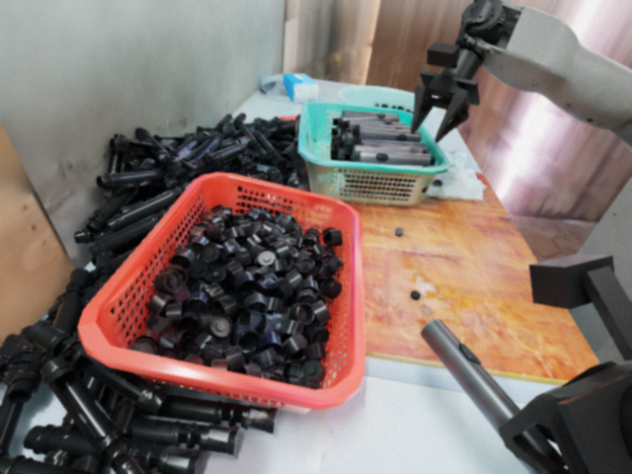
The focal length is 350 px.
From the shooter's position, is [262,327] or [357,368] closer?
[357,368]

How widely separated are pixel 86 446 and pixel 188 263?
19.9cm

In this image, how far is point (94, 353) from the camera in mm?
280

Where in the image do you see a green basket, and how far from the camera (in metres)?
[319, 170], 0.670 metres

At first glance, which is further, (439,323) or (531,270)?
(439,323)

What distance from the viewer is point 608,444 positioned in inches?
6.74

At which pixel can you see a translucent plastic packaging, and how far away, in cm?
(276,90), 130.9 cm

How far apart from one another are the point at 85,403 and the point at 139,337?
2.75 inches

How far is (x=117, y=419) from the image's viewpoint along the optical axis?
32.2 cm

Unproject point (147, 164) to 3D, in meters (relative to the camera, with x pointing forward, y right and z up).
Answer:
(0.567, -0.272, 0.117)

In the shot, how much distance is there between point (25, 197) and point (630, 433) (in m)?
0.56

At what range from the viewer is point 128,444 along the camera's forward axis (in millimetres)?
302

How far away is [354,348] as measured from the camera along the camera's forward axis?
0.34 m

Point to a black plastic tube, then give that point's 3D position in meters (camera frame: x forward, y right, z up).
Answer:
(140, 178), at (0.535, -0.267, 0.090)

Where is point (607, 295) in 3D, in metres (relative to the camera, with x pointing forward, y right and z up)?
(0.193, 0.160, -0.032)

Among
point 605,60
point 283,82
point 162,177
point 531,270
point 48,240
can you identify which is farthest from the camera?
point 283,82

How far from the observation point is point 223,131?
0.74m

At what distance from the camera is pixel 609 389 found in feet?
0.61

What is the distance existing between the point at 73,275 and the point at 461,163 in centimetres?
84.7

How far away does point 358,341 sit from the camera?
34.8 cm

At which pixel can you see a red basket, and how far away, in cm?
[220,186], 54.5 cm
